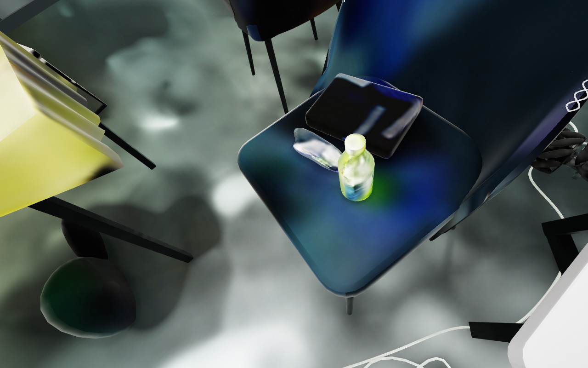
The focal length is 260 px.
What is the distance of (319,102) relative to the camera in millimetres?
620

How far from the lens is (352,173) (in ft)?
1.45

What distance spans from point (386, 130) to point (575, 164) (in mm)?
716

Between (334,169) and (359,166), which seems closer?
(359,166)

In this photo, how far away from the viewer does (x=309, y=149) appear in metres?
0.57

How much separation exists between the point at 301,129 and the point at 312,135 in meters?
0.03

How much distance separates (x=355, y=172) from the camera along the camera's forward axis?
439mm

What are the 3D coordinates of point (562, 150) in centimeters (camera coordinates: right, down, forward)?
(83.2, -10.3, 81.2)

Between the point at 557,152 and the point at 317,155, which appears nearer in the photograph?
the point at 317,155

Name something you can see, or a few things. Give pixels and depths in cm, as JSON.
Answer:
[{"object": "wrapper", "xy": [313, 152], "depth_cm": 56.6}, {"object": "black case", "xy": [393, 110], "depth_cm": 56.2}, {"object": "green bottle", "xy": [354, 172], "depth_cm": 43.8}]

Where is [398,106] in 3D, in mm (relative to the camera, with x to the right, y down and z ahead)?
(226, -168, 565)

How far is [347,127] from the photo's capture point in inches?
22.36

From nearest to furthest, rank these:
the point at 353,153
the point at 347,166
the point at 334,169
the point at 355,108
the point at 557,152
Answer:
the point at 353,153
the point at 347,166
the point at 334,169
the point at 355,108
the point at 557,152

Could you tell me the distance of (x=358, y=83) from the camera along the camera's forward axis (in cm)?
62.1

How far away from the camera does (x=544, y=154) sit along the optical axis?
33.09 inches

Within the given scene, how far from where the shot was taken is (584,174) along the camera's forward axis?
2.536ft

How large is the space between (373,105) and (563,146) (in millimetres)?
743
